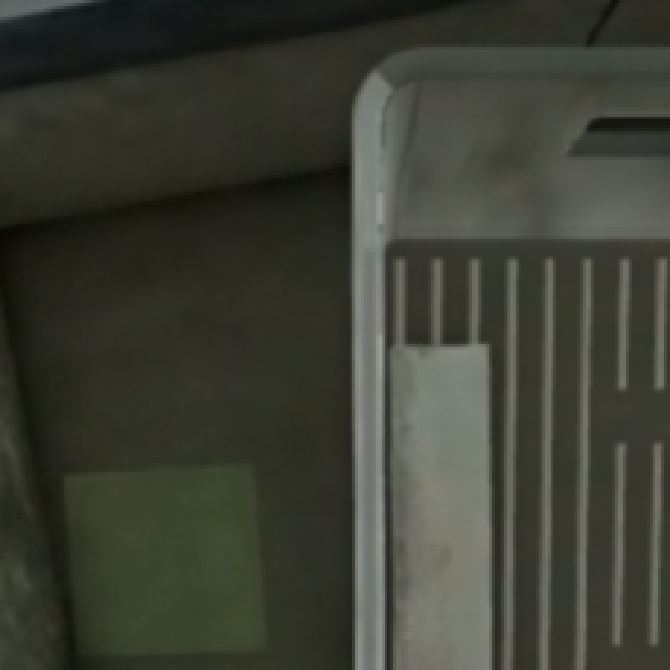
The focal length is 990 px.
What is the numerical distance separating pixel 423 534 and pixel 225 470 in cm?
5.6

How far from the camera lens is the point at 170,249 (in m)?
0.265

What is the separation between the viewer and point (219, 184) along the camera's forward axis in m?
0.263

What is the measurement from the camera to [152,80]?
0.181 m

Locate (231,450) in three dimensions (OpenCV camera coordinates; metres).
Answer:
(-0.027, 0.031, 0.261)

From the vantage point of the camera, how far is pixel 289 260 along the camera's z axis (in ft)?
0.868

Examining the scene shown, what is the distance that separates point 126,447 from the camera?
10.31 inches

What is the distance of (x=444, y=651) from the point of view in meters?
0.238

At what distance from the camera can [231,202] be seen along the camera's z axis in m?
0.266

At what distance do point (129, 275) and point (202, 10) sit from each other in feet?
0.384

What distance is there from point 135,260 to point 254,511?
73 millimetres

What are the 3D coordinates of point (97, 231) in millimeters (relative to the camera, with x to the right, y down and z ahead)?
(-62, -26, 266)

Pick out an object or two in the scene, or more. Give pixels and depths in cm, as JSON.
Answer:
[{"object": "white rectangular block", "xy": [452, 586], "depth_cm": 23.9}]

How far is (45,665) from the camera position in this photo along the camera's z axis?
0.788ft
